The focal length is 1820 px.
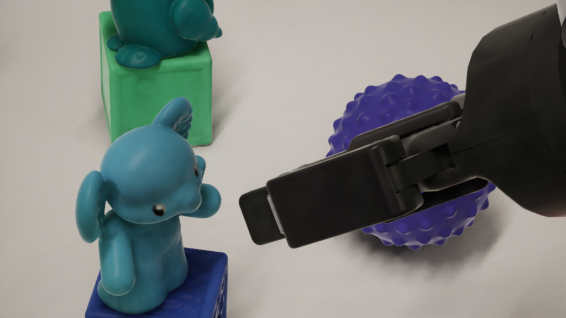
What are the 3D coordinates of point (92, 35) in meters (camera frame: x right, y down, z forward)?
(-0.111, -0.072, 1.059)

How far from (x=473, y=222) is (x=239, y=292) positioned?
0.402ft

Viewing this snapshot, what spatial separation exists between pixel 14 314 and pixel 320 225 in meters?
0.257

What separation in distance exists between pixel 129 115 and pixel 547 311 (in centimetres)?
24.1

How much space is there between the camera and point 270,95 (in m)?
1.018

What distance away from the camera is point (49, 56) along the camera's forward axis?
104.0 cm

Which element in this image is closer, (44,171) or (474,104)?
(474,104)

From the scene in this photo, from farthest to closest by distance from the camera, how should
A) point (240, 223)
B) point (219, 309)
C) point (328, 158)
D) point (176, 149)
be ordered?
point (240, 223) → point (219, 309) → point (176, 149) → point (328, 158)

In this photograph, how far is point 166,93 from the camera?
0.954 metres

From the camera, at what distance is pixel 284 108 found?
1009 millimetres

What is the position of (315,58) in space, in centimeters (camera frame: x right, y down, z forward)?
(1.9, -5.8, 104.9)

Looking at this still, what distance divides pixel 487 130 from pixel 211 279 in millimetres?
210

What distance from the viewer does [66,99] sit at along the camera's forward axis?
1008mm

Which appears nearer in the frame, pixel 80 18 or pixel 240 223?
pixel 240 223

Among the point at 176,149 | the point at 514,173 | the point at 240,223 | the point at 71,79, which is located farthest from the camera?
the point at 71,79

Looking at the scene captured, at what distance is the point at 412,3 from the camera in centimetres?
109.9

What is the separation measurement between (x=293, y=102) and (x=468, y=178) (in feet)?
1.193

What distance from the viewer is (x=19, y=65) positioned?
3.384 ft

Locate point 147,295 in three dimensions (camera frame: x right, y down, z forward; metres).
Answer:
(-0.059, 0.059, 0.790)

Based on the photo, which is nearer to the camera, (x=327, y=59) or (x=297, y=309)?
(x=297, y=309)

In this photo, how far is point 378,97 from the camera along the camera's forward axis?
88.6cm

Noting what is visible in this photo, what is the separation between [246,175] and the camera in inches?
37.81

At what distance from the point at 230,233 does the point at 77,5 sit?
22.7 centimetres
